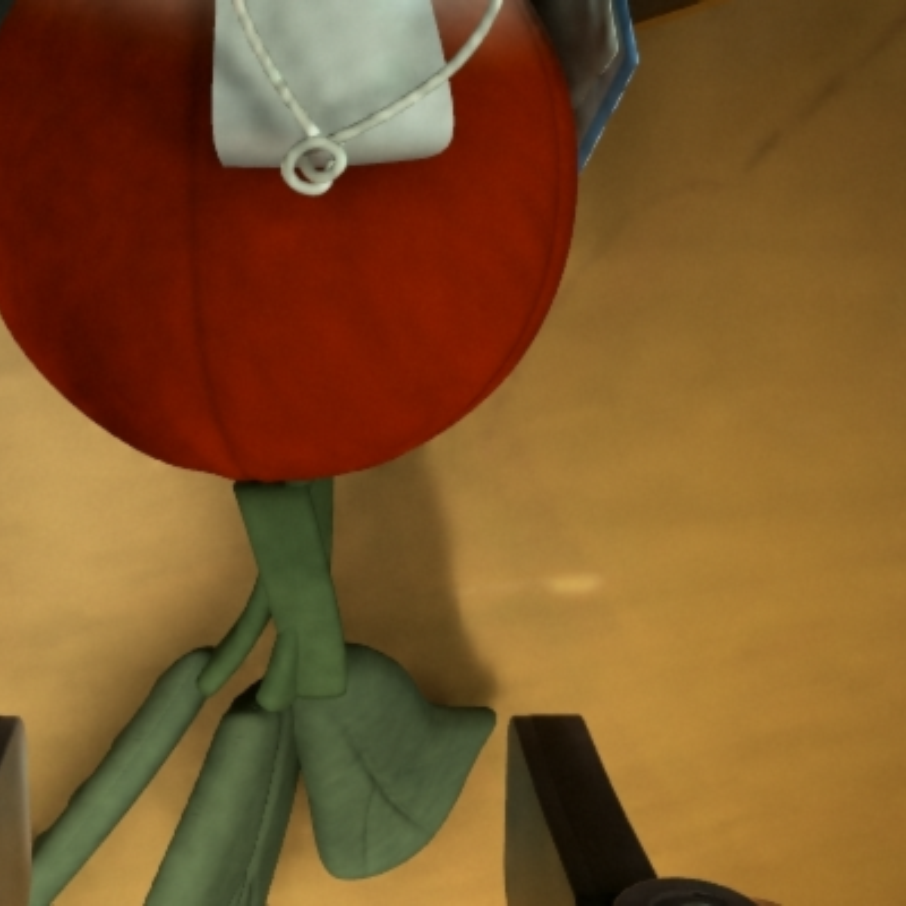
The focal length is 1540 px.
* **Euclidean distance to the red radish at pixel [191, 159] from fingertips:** 0.07 metres
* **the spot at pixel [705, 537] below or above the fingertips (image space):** above
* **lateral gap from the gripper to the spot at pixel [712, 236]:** right: 0.07 metres
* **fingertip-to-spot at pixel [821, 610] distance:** 0.14 metres
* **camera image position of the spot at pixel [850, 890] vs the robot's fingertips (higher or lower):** lower
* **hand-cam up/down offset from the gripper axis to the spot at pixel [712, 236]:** up: 0.05 metres
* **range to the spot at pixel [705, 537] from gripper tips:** 0.13 metres
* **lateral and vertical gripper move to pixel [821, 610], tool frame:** right: 0.09 metres; down: 0.02 metres
